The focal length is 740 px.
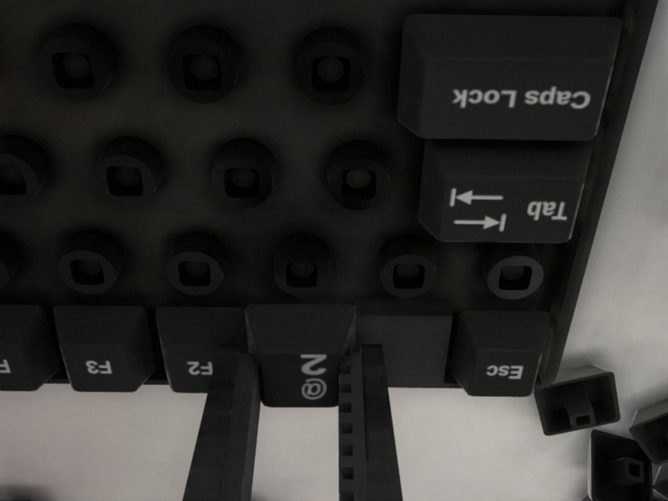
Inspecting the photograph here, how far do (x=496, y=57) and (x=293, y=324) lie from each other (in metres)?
0.052

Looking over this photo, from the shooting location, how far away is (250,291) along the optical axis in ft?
0.495

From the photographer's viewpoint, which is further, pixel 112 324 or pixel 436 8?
pixel 112 324

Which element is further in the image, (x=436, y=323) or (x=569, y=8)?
(x=436, y=323)

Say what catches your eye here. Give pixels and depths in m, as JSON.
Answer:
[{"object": "loose black keycap", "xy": [599, 404], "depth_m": 0.182}]

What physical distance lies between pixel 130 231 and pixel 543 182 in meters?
0.076

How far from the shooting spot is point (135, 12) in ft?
0.385

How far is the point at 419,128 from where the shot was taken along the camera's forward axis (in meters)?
0.117

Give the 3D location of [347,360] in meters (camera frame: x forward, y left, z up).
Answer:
(0.122, -0.002, -0.018)

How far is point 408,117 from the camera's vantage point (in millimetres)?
119

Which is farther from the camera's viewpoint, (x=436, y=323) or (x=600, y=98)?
(x=436, y=323)

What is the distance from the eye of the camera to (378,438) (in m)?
0.109

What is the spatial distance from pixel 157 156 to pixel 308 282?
0.121 ft

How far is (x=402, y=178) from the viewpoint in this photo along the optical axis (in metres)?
0.135

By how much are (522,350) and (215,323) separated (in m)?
0.061

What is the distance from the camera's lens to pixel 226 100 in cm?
12.6

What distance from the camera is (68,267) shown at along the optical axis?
13.9 cm

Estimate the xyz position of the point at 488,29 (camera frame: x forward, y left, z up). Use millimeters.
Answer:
(112, -23, 33)
